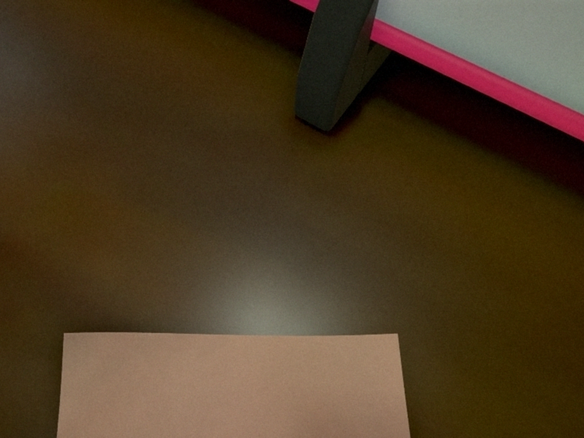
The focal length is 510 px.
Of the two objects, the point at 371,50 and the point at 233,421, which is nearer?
the point at 233,421

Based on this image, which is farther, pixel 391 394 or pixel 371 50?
pixel 371 50

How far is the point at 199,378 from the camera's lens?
0.375 feet

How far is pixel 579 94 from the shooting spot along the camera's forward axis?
0.122 metres

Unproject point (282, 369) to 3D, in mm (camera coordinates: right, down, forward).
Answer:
(-2, 34, 117)

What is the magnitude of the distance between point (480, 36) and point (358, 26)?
0.101 feet

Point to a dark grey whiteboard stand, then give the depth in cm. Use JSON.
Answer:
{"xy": [340, 68], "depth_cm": 12.7}

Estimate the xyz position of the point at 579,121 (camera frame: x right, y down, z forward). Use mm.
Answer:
(65, -22, 121)

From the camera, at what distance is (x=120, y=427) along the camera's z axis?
0.357 feet

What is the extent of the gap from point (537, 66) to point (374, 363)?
79 mm

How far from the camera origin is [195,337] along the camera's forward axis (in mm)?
118

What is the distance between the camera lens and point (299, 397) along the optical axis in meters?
0.114

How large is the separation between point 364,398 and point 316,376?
0.45 inches

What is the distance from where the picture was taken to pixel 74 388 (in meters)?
0.110

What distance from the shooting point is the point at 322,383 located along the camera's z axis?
11.6cm

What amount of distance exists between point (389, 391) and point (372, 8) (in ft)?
0.283

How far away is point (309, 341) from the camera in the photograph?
12.0 centimetres
